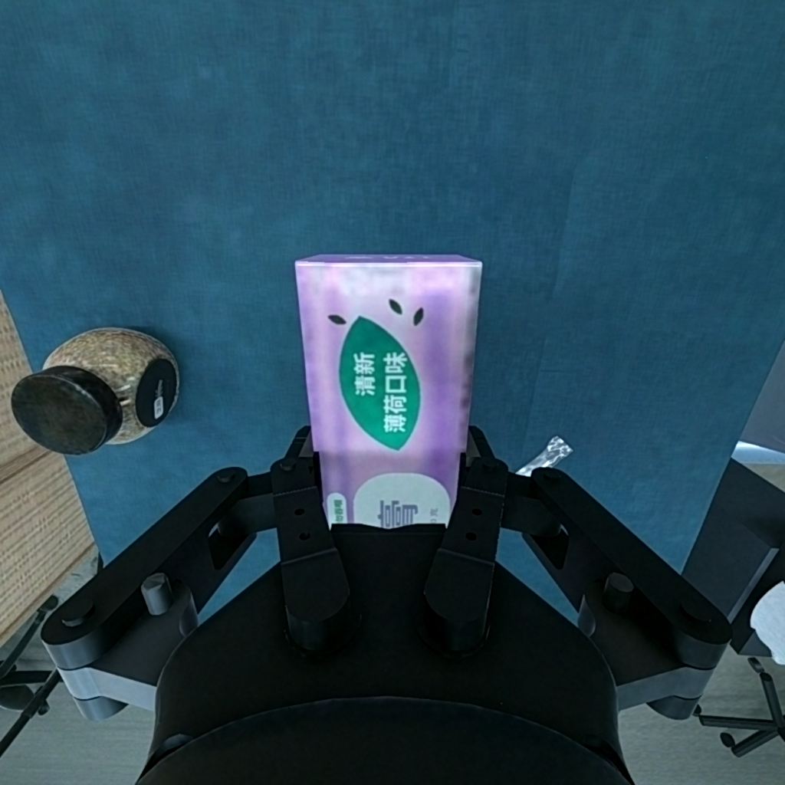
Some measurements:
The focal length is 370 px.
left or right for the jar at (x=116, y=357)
Left.
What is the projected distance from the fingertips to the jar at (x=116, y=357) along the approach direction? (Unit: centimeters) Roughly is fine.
12 centimetres.
